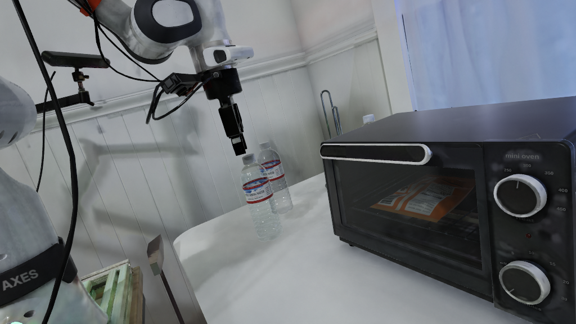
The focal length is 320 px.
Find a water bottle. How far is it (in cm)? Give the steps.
Location: (262, 206)
Endpoints: (250, 163), (272, 240)
Size in the image = sqrt((272 - 250)^2 + (240 - 163)^2) = 80 px
Actual size: about 17.8 cm
Depth = focal length * actual size / size in the image = 320 * 17.8 / 80 = 71.2 cm
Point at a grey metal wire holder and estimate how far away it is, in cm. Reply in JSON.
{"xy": [333, 111], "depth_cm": 83.0}
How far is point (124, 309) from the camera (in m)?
0.531
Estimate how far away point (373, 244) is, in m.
0.514
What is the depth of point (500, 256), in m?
0.341
